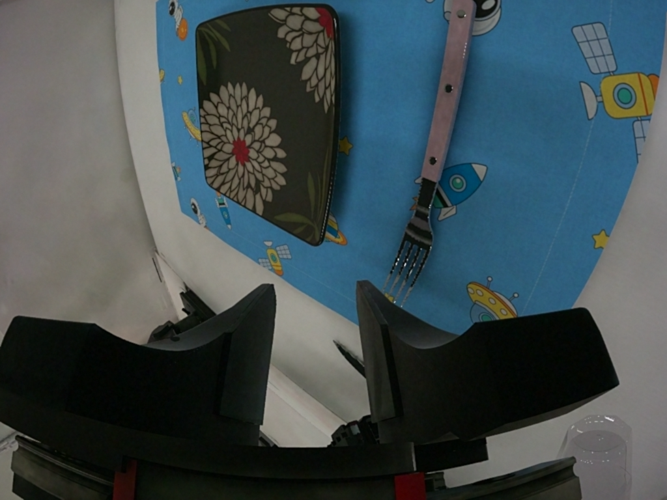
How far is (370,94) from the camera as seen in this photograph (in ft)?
0.660

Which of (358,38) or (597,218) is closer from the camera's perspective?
(597,218)

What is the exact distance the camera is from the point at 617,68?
9.5 centimetres

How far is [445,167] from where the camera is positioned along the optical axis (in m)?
0.191

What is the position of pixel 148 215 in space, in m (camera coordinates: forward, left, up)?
(0.727, 0.481, 0.090)

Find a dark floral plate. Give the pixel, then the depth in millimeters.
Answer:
(256, 55), 240 millimeters

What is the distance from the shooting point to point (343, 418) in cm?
46.7

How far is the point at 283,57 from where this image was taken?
223 millimetres

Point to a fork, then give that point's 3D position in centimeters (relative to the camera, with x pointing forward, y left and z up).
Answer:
(438,145), at (17.7, -6.3, 6.3)

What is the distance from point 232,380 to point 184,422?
28mm

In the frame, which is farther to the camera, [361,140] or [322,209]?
[322,209]

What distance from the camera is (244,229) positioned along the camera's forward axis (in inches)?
15.59

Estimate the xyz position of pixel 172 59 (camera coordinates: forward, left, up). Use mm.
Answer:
(348, 223, 265)

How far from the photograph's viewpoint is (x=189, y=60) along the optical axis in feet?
1.062

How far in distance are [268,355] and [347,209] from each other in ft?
0.530

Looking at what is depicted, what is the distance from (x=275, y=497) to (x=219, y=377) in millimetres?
60

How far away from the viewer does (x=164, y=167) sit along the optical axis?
1.687ft

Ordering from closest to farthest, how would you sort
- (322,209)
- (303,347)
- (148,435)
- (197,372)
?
1. (148,435)
2. (197,372)
3. (322,209)
4. (303,347)

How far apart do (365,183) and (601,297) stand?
0.621 feet
